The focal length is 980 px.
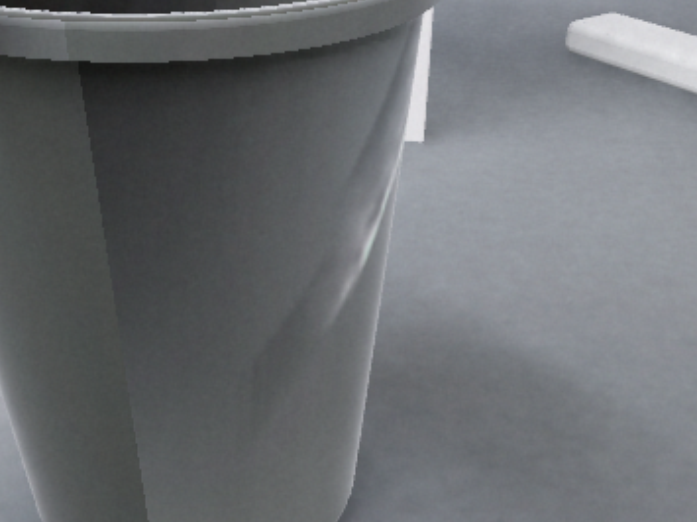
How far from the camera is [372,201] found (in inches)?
12.05

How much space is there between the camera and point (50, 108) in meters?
0.25

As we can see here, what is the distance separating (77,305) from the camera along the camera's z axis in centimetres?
28.4

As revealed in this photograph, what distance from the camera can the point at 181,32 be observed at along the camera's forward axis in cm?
23.3

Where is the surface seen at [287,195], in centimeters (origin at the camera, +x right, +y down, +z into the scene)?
(-1.7, -1.8, 27.5)

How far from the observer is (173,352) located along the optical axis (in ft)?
0.96

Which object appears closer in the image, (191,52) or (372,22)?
(191,52)

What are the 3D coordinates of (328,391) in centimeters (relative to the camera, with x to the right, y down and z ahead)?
(-0.7, 4.5, 33.3)

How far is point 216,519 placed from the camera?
335 millimetres

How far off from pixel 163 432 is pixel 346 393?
0.226ft

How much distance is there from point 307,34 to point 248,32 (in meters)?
0.02

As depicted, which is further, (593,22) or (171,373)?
(593,22)

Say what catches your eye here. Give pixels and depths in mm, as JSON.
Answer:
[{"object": "dark grey bucket", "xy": [211, 124], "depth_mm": 254}]

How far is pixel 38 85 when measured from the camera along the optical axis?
24.6 cm

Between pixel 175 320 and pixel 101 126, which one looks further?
pixel 175 320

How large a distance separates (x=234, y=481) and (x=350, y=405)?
0.170 ft

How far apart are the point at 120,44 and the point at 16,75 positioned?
33 millimetres

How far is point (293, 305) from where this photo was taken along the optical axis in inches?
11.74
